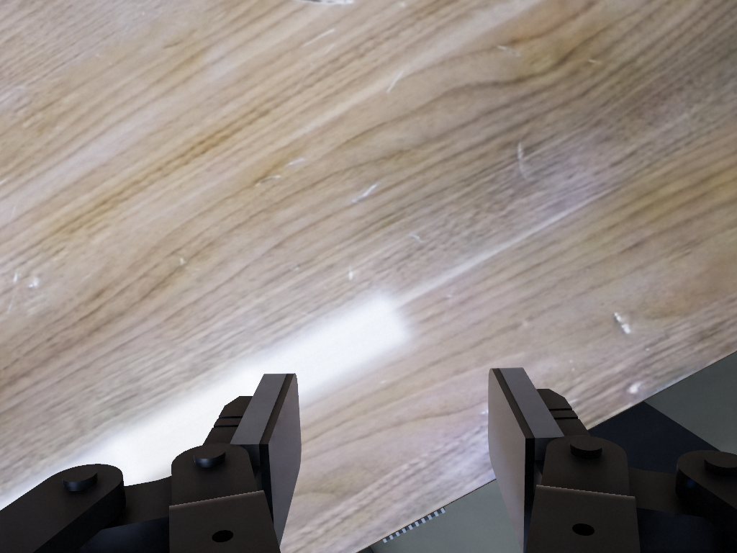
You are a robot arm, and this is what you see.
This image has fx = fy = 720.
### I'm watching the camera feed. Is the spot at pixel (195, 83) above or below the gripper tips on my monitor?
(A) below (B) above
(B) above

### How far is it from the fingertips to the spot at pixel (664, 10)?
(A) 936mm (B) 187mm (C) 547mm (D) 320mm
(D) 320mm

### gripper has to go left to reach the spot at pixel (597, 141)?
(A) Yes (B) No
(B) No

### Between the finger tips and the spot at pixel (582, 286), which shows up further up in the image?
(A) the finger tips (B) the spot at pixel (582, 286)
(B) the spot at pixel (582, 286)

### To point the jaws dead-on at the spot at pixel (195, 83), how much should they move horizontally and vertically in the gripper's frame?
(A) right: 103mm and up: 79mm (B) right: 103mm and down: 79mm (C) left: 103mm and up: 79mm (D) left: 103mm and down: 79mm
(C) left: 103mm and up: 79mm

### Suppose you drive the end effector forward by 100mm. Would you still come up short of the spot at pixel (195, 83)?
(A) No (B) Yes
(B) Yes

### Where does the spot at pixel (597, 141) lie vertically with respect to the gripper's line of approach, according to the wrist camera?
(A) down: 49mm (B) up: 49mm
(B) up: 49mm

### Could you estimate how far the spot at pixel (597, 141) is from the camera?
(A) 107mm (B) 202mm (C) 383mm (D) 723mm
(C) 383mm

